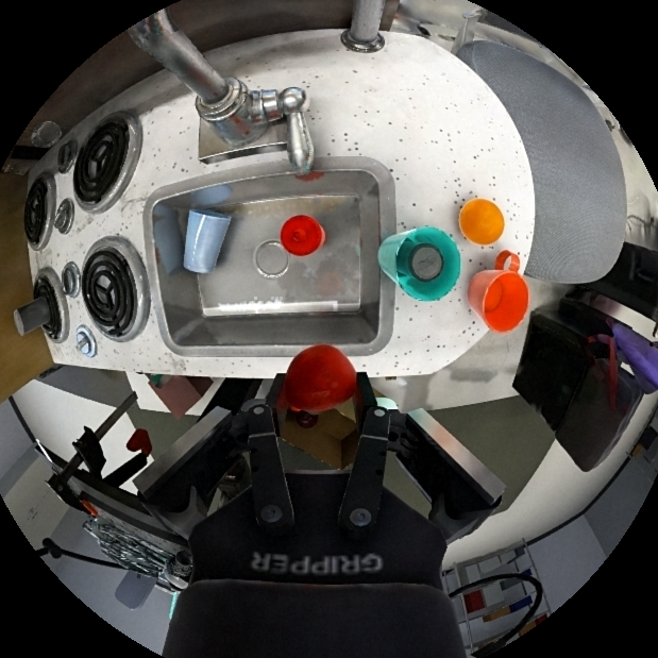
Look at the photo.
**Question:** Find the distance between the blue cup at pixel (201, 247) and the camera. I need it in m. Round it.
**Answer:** 0.23 meters

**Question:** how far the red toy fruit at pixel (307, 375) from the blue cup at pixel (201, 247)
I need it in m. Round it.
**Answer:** 0.20 meters

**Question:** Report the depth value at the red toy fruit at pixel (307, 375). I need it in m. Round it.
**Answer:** 0.13 meters

